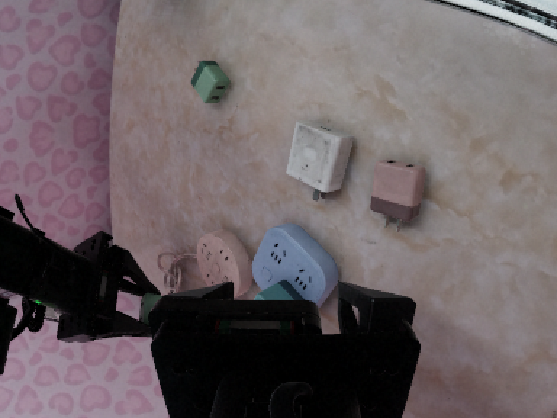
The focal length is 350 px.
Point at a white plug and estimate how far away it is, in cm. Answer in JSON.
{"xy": [314, 150], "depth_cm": 31.7}
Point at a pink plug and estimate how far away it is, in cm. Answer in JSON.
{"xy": [405, 193], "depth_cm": 27.3}
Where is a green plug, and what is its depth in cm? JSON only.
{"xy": [212, 79], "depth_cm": 39.1}
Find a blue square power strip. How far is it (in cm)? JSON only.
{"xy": [276, 261], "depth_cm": 39.8}
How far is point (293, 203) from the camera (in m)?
0.398
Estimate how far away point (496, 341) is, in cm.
27.2
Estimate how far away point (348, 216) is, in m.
0.351
